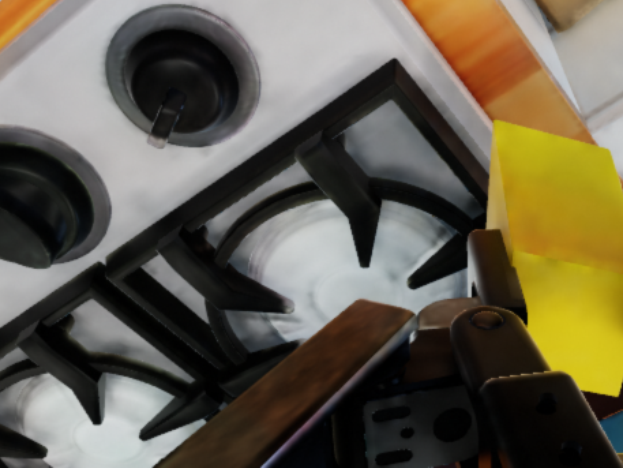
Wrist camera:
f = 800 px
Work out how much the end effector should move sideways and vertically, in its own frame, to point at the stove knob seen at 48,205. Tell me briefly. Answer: It's 15.6 cm to the left and 2.4 cm down.
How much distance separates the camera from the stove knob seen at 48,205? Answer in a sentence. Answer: The z-distance from the camera to the stove knob seen at 48,205 is 27.4 cm.
